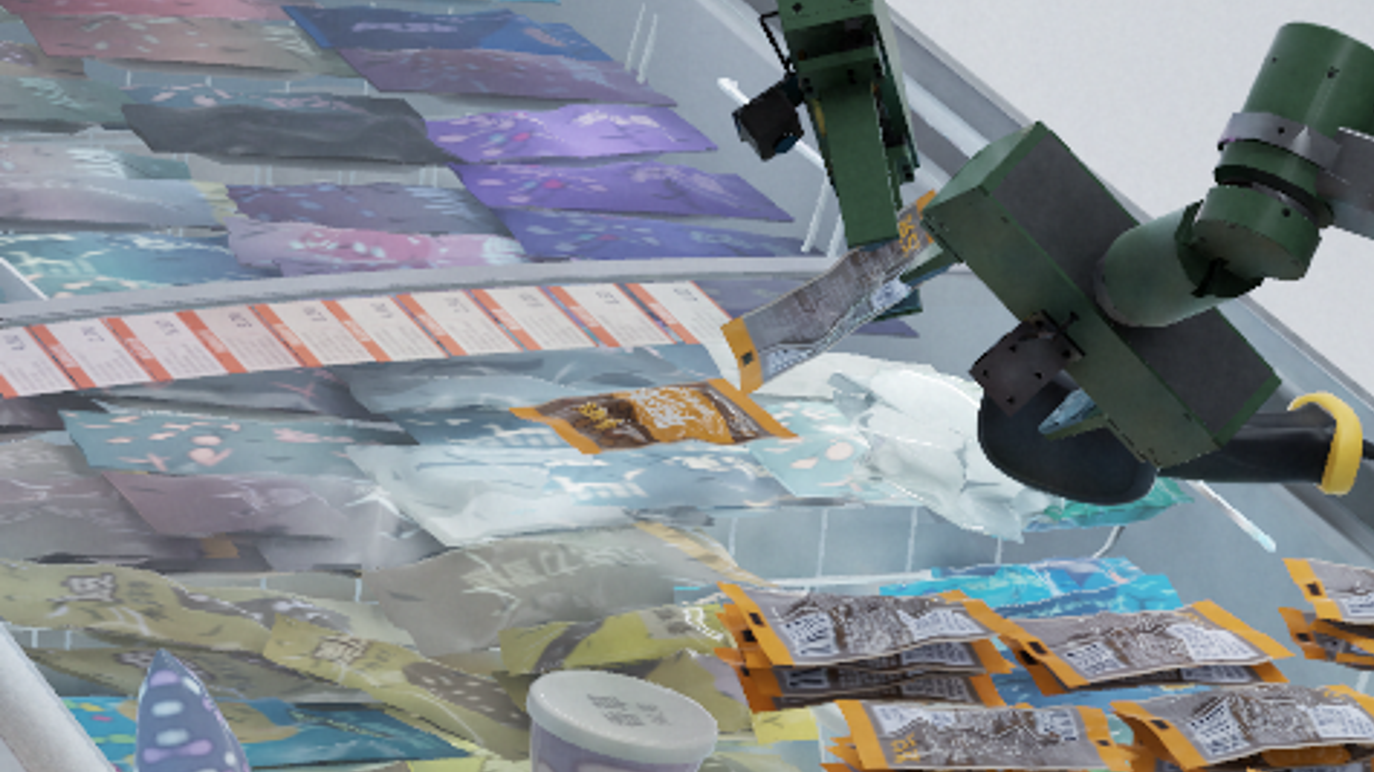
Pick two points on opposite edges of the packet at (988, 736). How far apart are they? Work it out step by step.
Real size ~ 11.3 cm
Endpoints: (850, 734), (1110, 739)
Size in the image = sqrt((1110 - 850)**2 + (739 - 734)**2) = 260 px
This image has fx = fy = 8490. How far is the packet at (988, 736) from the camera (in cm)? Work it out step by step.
Distance from the camera = focal length * real size / size in the image = 8490 * 11.3 / 260 = 369.0 cm
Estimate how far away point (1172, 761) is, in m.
3.602
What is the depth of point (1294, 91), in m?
3.474
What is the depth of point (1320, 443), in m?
3.995
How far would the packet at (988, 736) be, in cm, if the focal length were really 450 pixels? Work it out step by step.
Distance from the camera = focal length * real size / size in the image = 450 * 11.3 / 260 = 19.6 cm
